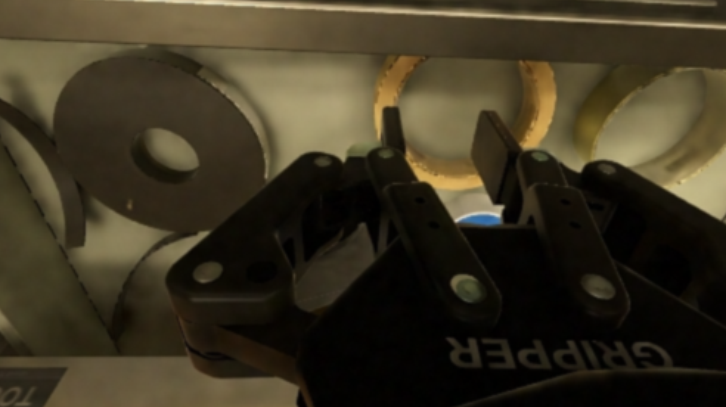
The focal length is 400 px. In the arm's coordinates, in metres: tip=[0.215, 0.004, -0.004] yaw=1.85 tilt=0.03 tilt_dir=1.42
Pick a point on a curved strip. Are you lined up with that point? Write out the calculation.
Curved strip: pixel (73, 196)
Spot straight below the gripper: (412, 70)
Gap right in the image ≈ -0.212 m
Gap up in the image ≈ -0.091 m
Image right, in the arm's axes = (cos(yaw), sin(yaw)) = (cos(1.85), sin(1.85)) = (-0.276, 0.961)
Image up, in the arm's axes = (-sin(yaw), cos(yaw)) = (-0.961, -0.276)
Move = gap right · image right + gap up · image up = -0.212 · (-0.276, 0.961) + (-0.091) · (-0.961, -0.276) = (0.146, -0.179) m
Target = tip + move = (0.215, 0.004) + (0.146, -0.179) = (0.361, -0.175) m
Distance to move = √(0.146² + (-0.179)²) = 0.231 m
Lined up (within 0.02 m)? 0.231 ≥ 0.02, so no
